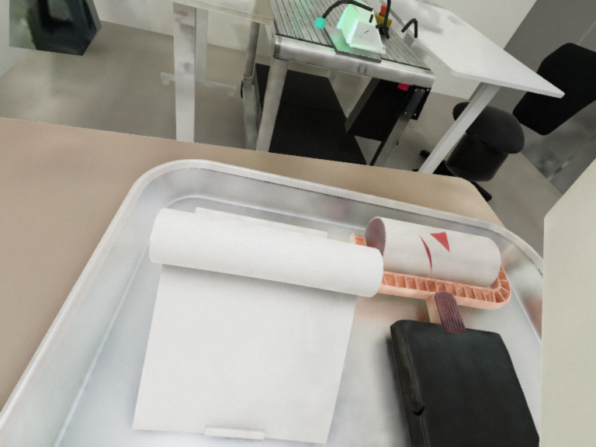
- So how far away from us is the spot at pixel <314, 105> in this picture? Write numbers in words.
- One thousand eight hundred twenty-two millimetres.
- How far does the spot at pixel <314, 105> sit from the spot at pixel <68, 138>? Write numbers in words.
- One thousand six hundred seventy-eight millimetres.
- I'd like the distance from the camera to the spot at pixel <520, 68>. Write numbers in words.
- One thousand five hundred eleven millimetres.
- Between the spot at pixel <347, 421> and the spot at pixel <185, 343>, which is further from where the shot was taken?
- The spot at pixel <347, 421>.
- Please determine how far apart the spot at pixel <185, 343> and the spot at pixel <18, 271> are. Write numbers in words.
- One hundred twenty-eight millimetres.
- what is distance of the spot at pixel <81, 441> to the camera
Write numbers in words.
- One hundred fifty-one millimetres.
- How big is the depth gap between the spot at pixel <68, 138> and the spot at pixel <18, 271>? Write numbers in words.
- Eighty-seven millimetres.
